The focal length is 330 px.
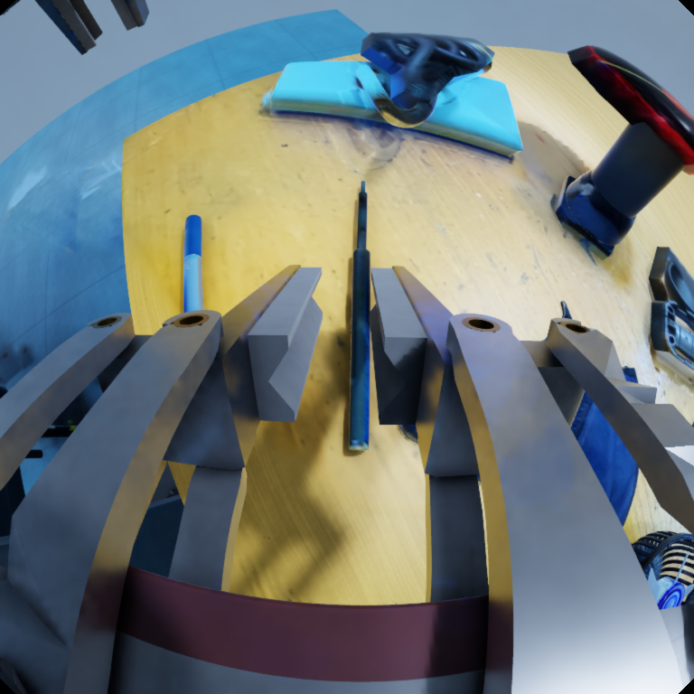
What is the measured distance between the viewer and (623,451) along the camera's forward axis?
122 millimetres

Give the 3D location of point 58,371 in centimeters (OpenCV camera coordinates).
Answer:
(-3.8, 0.3, 3.1)

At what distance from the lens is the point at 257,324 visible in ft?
0.204

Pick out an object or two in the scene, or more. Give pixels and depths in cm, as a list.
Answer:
- blue marker pen (190, 237): 15.2 cm

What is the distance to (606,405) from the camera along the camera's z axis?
3.1cm

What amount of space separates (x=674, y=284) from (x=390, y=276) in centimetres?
19.7

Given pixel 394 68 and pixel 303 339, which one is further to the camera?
pixel 394 68

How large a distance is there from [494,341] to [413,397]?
0.97 inches

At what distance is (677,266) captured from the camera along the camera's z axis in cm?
13.7

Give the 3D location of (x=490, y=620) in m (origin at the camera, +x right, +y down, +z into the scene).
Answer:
(0.008, 0.016, 0.013)

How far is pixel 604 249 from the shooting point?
14.9cm

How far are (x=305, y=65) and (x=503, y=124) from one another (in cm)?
14.8

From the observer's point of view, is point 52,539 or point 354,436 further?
point 354,436

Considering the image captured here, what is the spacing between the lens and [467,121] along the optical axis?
0.161 meters

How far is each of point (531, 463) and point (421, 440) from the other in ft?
0.127

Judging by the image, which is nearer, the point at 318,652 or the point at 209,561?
the point at 318,652

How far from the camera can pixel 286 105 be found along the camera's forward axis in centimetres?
17.8

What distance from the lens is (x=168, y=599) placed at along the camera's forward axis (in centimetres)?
1.5
